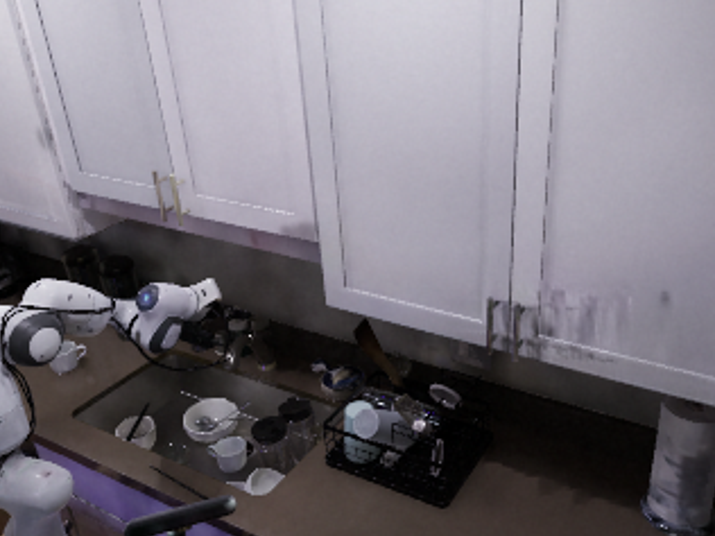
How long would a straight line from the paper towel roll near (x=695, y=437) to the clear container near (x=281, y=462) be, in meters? 1.07 meters
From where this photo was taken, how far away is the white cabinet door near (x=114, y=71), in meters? 1.69 meters
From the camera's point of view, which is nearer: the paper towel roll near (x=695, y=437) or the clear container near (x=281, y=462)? the paper towel roll
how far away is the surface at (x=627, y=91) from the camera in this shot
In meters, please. 1.05 meters
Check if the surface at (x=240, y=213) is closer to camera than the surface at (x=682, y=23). no
